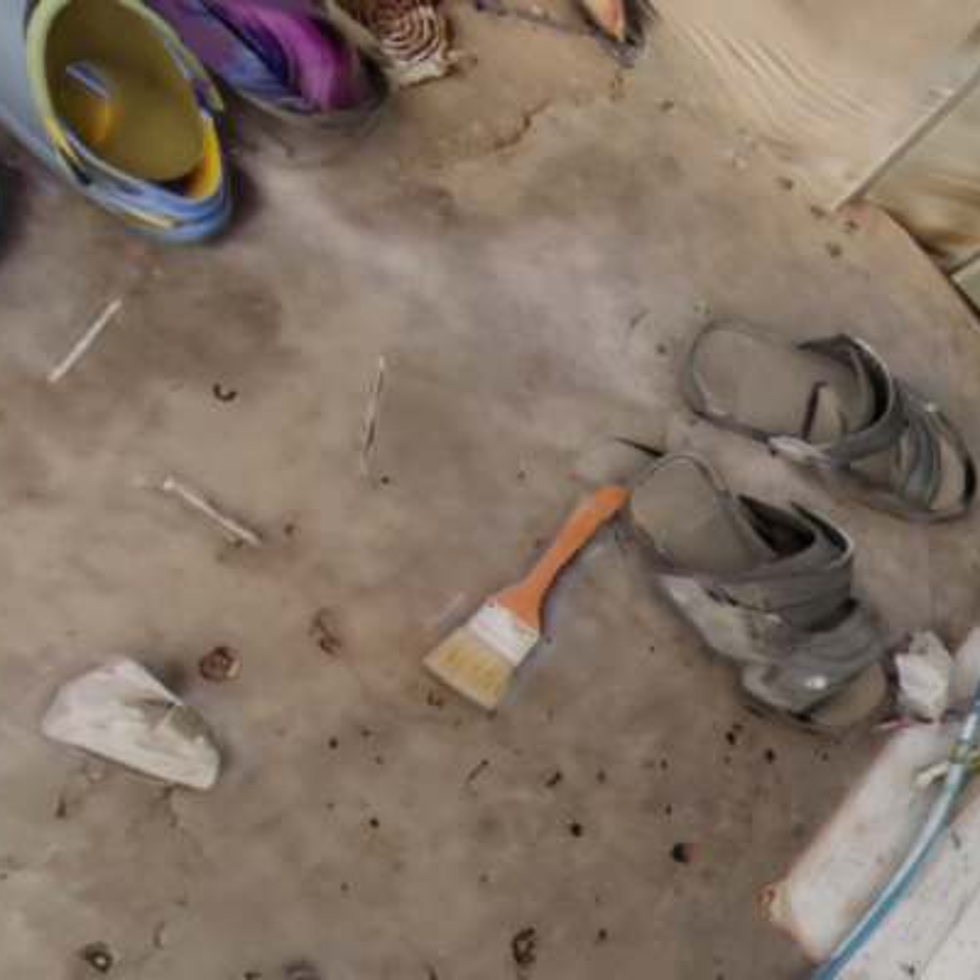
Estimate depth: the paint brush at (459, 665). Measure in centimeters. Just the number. 57.2
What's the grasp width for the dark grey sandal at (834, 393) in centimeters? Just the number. 9.0
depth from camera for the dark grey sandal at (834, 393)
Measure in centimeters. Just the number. 66.9
